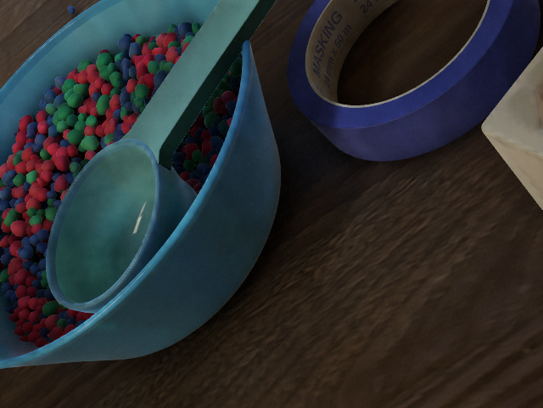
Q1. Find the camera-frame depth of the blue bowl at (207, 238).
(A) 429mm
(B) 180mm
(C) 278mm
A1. (C) 278mm

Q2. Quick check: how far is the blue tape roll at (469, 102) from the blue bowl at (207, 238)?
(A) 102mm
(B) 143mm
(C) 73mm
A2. (A) 102mm

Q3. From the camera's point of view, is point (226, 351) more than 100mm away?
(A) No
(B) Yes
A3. (B) Yes

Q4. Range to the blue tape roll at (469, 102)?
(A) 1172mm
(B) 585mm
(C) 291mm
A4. (C) 291mm

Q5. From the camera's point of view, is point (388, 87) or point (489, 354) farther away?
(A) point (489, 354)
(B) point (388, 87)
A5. (B) point (388, 87)

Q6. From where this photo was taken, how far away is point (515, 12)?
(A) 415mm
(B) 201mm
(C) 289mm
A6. (C) 289mm

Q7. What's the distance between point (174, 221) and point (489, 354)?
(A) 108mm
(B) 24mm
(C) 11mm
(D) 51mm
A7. (A) 108mm

